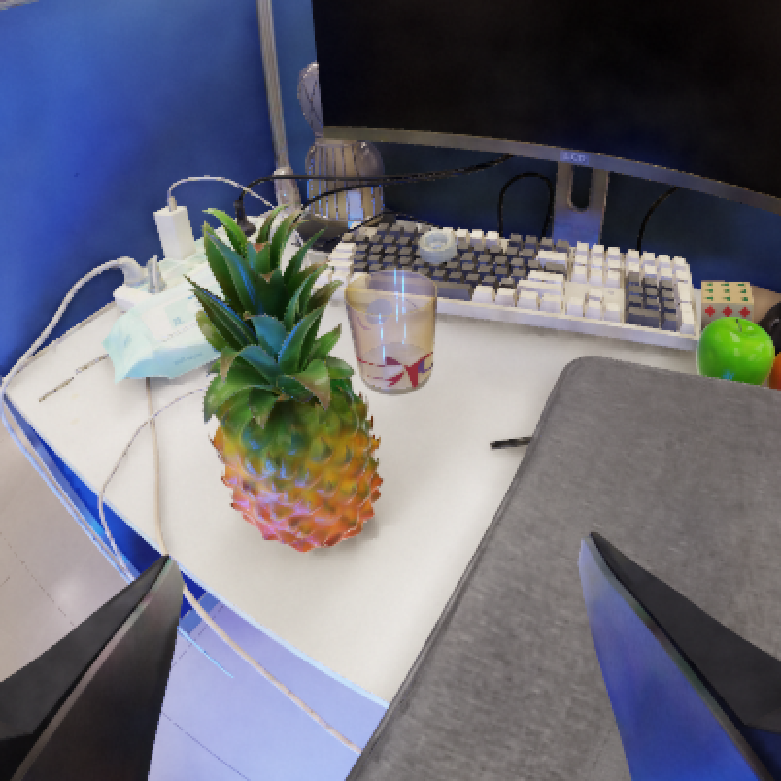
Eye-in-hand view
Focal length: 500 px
Are the gripper and the pineapple @ (288, 408) aligned to within 0.03 m?
a) No
b) Yes

a

depth of the clear cup
a) 0.407 m
b) 0.743 m

a

What's the depth of the pineapple @ (288, 408) in this frame?
a) 0.476 m
b) 0.267 m

b

Tell me the horizontal and vertical moves to align the end effector with pixel (492, 694).
a) 0.058 m to the left; 0.168 m down
b) 0.058 m to the left; 0.168 m up
c) 0.058 m to the right; 0.168 m down
d) 0.058 m to the right; 0.168 m up

c

Tell me whether the clear cup is left or right of the end effector.
a) left
b) right

b

Determine if pixel (750, 397) is positioned left of the end effector.
a) Yes
b) No

b

What's the distance to pixel (750, 397) from the camera position?
a) 0.171 m
b) 0.348 m
c) 0.710 m
d) 0.084 m

b

